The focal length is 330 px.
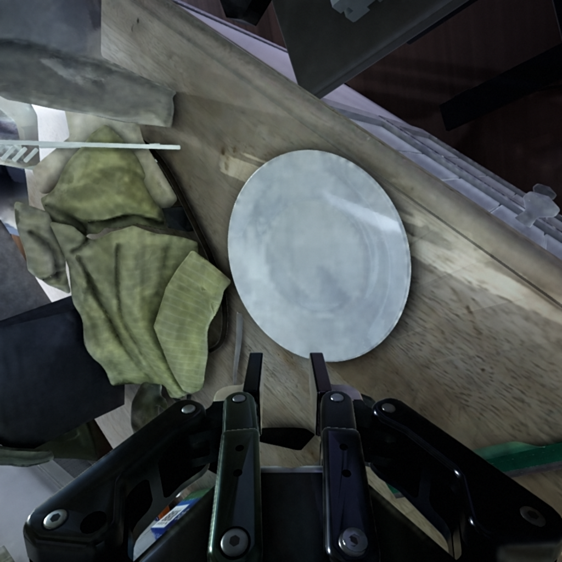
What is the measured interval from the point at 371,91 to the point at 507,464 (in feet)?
3.78

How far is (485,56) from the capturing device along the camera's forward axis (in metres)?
0.90

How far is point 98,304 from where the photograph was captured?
38.3 cm

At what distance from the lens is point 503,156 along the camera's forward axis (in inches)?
36.54

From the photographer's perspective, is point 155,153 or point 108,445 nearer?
point 155,153

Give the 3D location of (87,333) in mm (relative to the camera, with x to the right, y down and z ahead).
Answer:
(-233, 64, 403)

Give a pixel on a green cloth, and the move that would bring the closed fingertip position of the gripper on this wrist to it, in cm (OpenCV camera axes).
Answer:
(136,284), offset (-15.5, -4.3, 17.7)

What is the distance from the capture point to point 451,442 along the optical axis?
106 mm

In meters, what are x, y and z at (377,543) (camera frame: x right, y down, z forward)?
(0.021, 0.057, 0.073)

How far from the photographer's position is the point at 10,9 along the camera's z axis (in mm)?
232

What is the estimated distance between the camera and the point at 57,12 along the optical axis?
0.26 m

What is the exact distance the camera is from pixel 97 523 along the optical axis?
0.09 m

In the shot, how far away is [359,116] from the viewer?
1.311 feet

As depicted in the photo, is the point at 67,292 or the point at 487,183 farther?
the point at 487,183

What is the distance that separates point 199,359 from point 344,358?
19.5cm

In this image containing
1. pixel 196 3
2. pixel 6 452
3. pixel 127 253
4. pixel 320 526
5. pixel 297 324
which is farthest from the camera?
pixel 196 3

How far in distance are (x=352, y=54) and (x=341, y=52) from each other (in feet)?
0.04

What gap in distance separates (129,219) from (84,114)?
0.13 m
